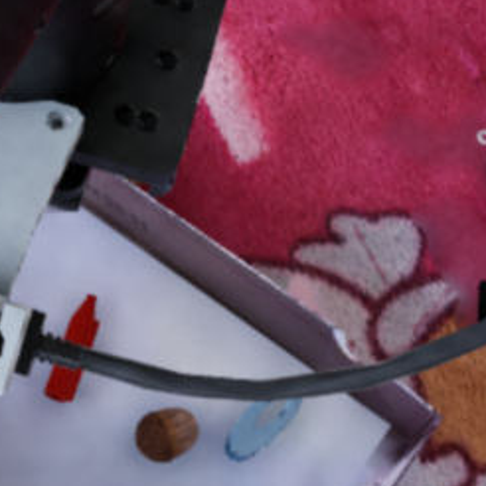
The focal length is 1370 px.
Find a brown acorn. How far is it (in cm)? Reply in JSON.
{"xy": [170, 437], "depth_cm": 46.8}
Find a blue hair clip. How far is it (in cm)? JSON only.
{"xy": [242, 437], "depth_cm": 47.5}
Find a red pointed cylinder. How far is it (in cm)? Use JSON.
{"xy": [85, 313], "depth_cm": 48.9}
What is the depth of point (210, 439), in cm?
48.6
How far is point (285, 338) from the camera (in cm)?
49.3
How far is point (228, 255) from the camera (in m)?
0.475
